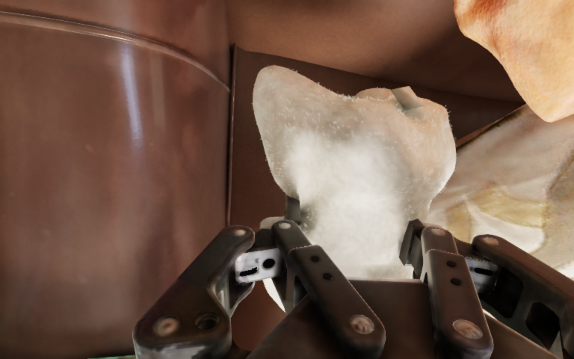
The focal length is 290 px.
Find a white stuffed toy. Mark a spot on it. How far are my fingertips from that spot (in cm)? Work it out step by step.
Where the fingertips would meet: pixel (339, 207), depth ≈ 17.1 cm
White stuffed toy: pixel (345, 171), depth ≈ 12.9 cm
Forward = object depth − fingertip depth = 12.9 − 17.1 = -4.2 cm
Right of the fingertips ≈ -0.5 cm
Down from the fingertips ≈ -2.0 cm
Straight-line distance = √(forward² + right² + down²) = √((-4.2)² + (-0.5)² + (-2.0)²) = 4.7 cm
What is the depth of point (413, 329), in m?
0.078
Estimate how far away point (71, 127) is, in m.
0.151
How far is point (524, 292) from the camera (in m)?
0.101
